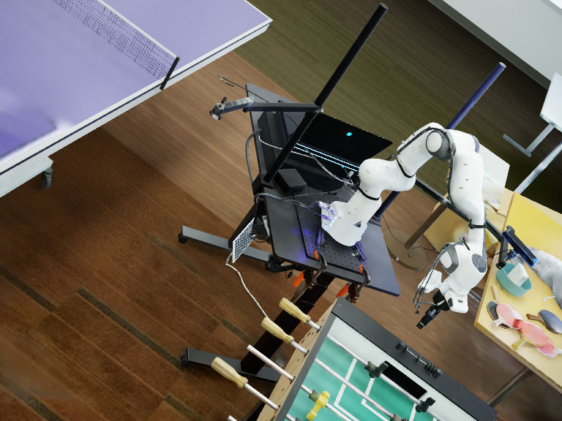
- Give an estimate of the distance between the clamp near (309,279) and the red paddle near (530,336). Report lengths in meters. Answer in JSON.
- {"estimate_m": 1.19}
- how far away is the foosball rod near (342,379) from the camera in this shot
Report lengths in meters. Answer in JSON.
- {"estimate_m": 2.71}
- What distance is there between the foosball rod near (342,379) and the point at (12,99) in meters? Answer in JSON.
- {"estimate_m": 1.59}
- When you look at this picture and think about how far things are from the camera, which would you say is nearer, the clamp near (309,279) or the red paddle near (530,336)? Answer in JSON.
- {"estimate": "clamp"}
